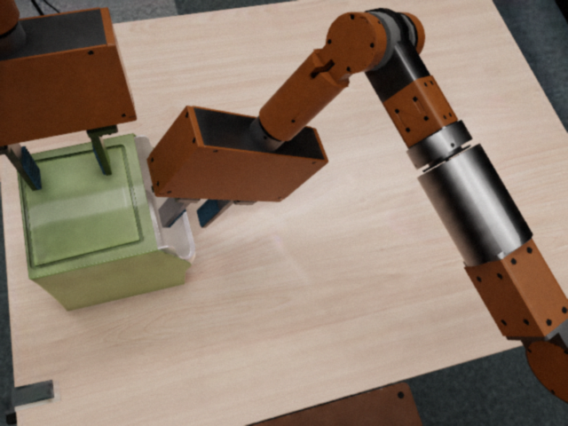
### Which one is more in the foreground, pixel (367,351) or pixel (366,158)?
pixel (367,351)

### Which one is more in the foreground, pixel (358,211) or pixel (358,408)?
pixel (358,211)

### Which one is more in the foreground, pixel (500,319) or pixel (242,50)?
pixel (500,319)

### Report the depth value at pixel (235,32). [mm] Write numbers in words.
seven hundred ninety-eight millimetres

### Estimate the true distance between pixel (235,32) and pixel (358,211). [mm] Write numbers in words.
three hundred forty-six millimetres

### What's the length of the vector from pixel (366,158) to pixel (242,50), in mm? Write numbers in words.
two hundred fifty-five millimetres

